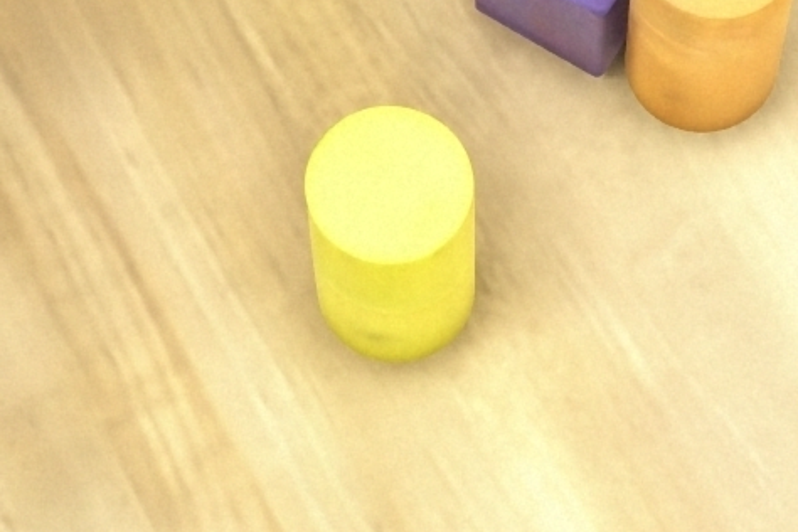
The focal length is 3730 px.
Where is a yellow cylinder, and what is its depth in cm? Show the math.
Pixel: (389, 251)
Opposite edges: (309, 234), (474, 234)
Size in pixels = 474 - 309 = 165 px
Real size ≈ 3.7 cm
Depth = focal length · real size / size in pixels = 3730 · 3.7 / 165 = 83.6 cm
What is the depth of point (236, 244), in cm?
91.3
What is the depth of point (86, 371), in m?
0.902
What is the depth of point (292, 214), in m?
0.916
